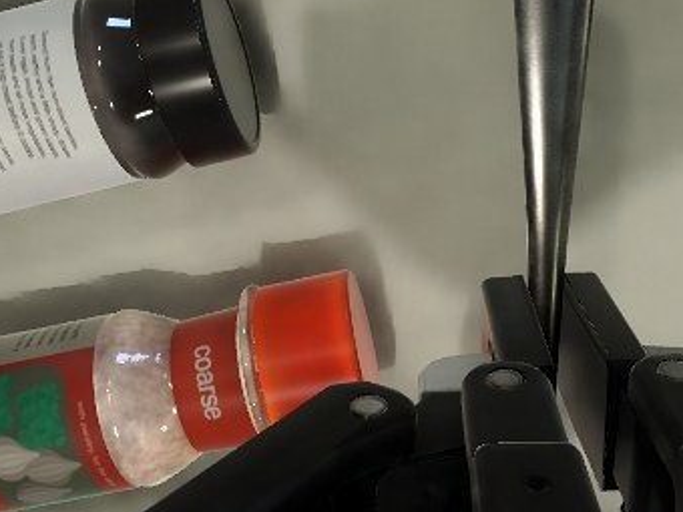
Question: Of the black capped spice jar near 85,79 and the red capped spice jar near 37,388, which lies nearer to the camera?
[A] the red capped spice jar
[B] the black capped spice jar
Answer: [B] the black capped spice jar

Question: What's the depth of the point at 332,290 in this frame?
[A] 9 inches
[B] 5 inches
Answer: [A] 9 inches

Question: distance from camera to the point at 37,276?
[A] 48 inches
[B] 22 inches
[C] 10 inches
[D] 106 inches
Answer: [C] 10 inches

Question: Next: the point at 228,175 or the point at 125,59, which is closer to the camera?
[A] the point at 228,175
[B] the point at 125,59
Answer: [B] the point at 125,59

